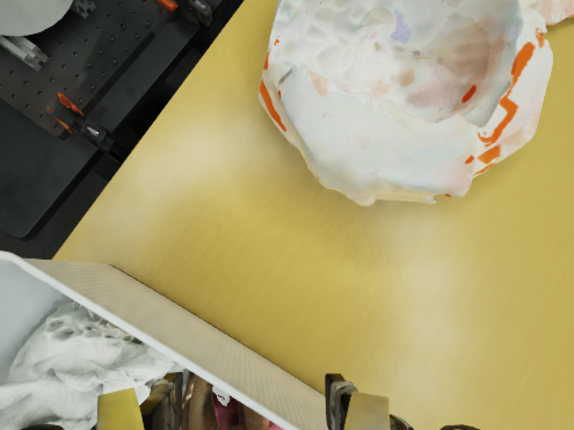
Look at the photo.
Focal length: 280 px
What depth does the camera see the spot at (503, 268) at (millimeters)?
Maybe 406 mm.
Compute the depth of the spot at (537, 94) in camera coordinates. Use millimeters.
346 mm or so.
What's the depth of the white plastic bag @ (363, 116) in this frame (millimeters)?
Looks like 273 mm.
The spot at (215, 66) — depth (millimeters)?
Roughly 401 mm.
